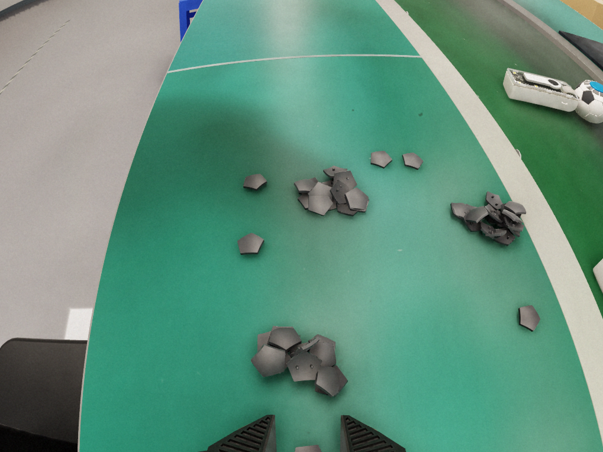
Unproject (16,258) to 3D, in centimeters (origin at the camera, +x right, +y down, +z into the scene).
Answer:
(-114.9, 11.4, 112.6)

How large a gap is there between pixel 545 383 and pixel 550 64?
1.926 ft

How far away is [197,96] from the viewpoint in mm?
388

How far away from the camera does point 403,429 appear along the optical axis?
0.178m

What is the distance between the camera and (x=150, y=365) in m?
0.205

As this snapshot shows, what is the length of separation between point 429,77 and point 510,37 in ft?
1.134

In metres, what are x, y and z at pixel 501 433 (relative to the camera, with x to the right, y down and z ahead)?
(0.121, 0.126, 0.169)

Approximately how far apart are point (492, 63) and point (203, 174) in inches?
18.57

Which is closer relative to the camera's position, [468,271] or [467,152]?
[468,271]

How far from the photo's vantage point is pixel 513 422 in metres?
0.172

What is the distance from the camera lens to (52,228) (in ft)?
3.962

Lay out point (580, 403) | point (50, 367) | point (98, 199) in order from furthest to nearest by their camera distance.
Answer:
point (98, 199)
point (50, 367)
point (580, 403)

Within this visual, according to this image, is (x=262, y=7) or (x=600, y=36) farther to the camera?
(x=600, y=36)

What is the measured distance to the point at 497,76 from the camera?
0.446 meters

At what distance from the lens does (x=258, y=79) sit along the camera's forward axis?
40.3cm

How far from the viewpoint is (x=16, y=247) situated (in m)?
1.159

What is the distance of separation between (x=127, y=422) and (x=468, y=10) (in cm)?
89.1
